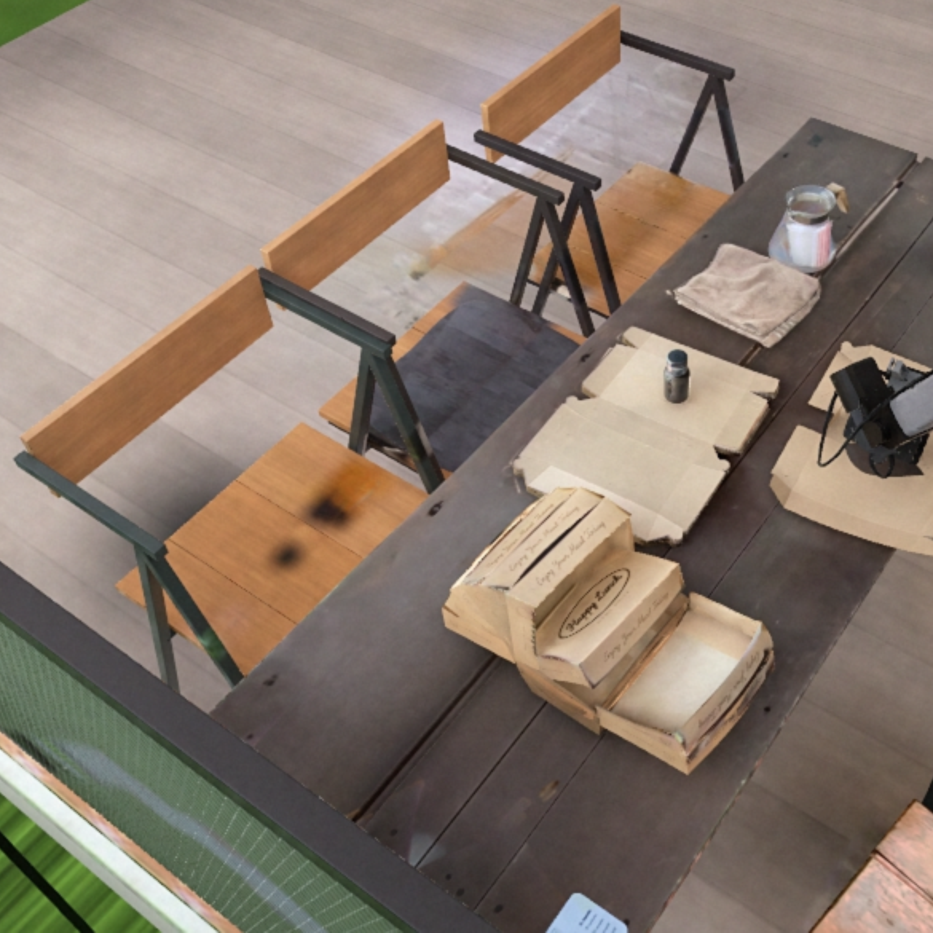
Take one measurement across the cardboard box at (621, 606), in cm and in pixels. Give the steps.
Real size ≈ 21.0 cm
Endpoints: (556, 686), (662, 558)
Size in the image = √((662 − 556)² + (686 − 558)²) = 166 px
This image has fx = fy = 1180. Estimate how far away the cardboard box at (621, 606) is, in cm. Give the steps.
Distance from the camera = focal length × real size / size in the image = 1180 × 21.0 / 166 = 149.3 cm
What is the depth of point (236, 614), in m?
1.882
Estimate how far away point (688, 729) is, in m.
1.329
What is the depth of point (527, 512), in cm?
152.0
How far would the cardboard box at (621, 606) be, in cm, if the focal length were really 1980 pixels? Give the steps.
Distance from the camera = focal length × real size / size in the image = 1980 × 21.0 / 166 = 250.5 cm
